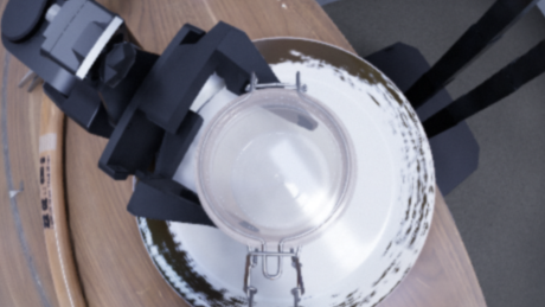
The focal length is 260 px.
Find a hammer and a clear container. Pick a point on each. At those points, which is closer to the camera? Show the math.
Hammer: pixel (63, 266), depth ≈ 17.9 cm
Clear container: pixel (296, 154), depth ≈ 11.4 cm
Compare the depths: 11.4 < 17.9
Answer: clear container
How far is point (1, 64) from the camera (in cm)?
26.5
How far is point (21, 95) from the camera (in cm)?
24.8
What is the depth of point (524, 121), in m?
1.138
